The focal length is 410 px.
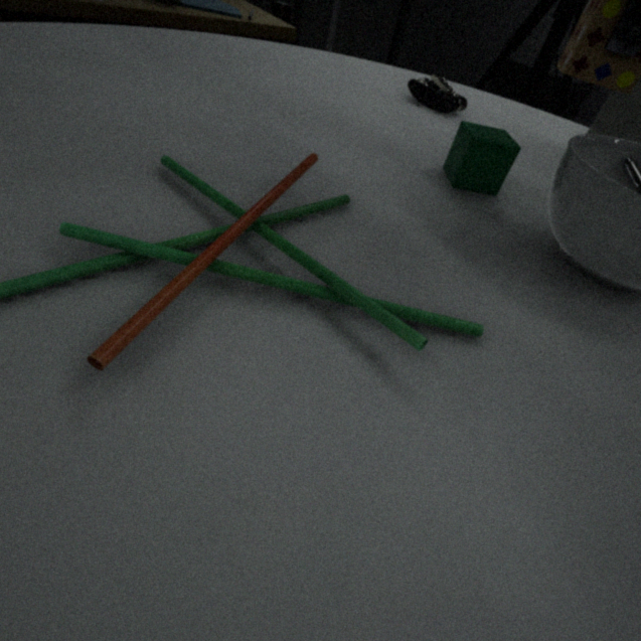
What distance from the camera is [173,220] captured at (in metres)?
0.280

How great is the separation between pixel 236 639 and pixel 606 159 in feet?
1.412

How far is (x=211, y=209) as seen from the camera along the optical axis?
300 millimetres

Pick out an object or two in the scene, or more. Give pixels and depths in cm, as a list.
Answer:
- patterned cube (581, 57): 31.7 cm
- green straw (14, 290): 20.2 cm
- green cube (492, 147): 38.3 cm
- orange straw (122, 340): 17.7 cm

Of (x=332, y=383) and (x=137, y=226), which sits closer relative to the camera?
(x=332, y=383)

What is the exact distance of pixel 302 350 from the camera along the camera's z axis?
216 millimetres

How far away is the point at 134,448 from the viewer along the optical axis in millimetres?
162

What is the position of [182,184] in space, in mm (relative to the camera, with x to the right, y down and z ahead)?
(-107, -106, 318)

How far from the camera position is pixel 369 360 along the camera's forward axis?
0.722 feet

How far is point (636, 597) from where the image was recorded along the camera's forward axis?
0.157 metres

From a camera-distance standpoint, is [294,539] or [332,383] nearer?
[294,539]

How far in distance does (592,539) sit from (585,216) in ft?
0.699

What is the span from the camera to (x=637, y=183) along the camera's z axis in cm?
32.7

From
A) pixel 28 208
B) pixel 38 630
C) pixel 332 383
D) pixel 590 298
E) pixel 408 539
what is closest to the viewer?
pixel 38 630

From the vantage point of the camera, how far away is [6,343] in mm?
186

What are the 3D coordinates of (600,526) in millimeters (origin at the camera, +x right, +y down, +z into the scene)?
(120, 88, 175)

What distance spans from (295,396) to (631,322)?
0.852 feet

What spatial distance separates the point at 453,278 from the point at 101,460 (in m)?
0.241
